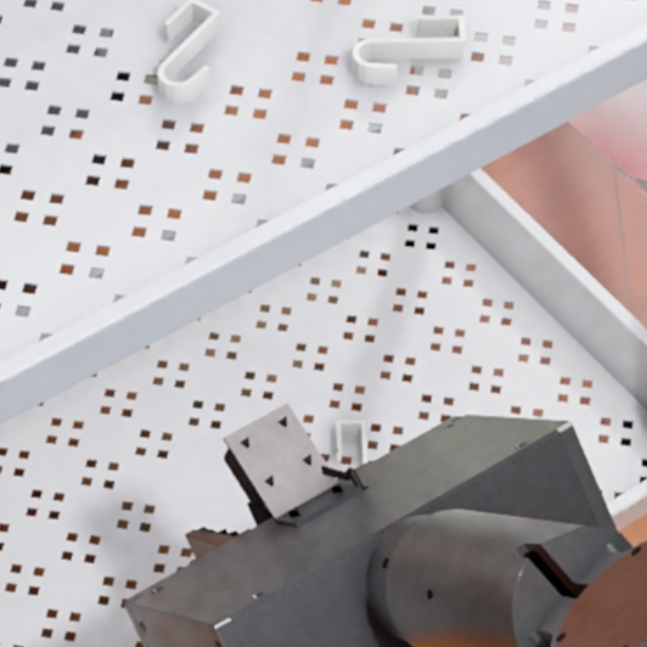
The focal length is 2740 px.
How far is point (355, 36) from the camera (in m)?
0.95
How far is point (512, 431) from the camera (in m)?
0.93
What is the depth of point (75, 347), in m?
0.84
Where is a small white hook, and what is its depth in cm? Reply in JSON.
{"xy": [452, 52], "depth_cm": 94.2}
